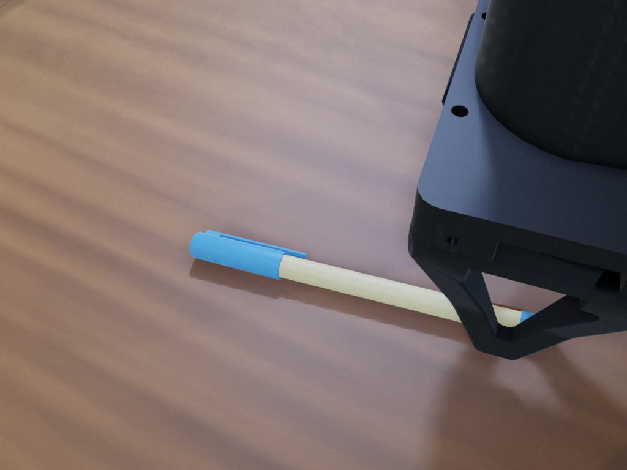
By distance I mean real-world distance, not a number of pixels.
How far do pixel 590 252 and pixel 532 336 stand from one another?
0.08 m

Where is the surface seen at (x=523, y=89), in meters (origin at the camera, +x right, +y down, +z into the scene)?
(0.045, -0.031, 0.148)

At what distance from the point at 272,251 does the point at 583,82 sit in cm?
15.0

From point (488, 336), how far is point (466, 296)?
32 mm

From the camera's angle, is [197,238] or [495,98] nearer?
[495,98]

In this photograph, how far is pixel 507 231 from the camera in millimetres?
141

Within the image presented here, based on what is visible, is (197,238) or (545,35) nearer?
(545,35)

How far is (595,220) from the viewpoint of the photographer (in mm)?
141

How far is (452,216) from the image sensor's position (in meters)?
0.14

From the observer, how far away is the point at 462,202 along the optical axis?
0.471 ft

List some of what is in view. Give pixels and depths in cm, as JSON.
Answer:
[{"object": "blue capped beige pen", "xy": [405, 296], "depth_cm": 25.3}]

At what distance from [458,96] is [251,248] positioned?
12.3 cm

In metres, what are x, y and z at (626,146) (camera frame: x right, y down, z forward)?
(0.065, -0.018, 0.145)

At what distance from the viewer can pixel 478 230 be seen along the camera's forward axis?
0.14m

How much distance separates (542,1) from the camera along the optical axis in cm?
13.3

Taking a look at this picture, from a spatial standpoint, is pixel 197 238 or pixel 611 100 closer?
pixel 611 100

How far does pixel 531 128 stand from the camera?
0.15 metres

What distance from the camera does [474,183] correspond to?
0.15 m
